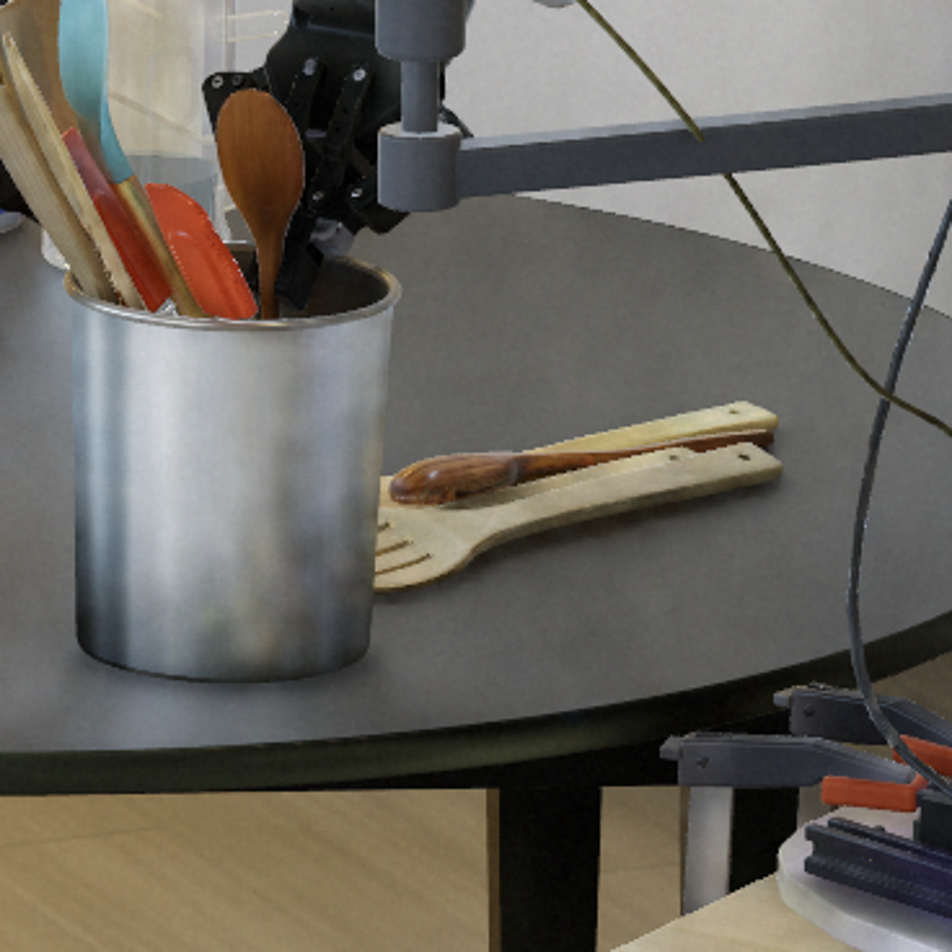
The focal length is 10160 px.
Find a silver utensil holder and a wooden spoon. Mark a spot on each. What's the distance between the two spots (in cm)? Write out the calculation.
Silver utensil holder: at (195, 433), depth ~ 428.6 cm
Wooden spoon: at (265, 197), depth ~ 434.0 cm
Gap in the image plane ~ 10.3 cm
Depth gap = 434.0 - 428.6 = 5.4 cm
Distance = sqrt(gap in the image plane**2 + depth gap**2) = sqrt(10.3**2 + 5.4**2) = 11.6 cm
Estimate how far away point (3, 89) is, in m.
4.266
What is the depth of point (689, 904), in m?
4.242
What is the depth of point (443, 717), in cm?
427.8
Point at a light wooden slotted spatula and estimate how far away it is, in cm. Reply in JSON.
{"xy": [451, 544], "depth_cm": 450.0}
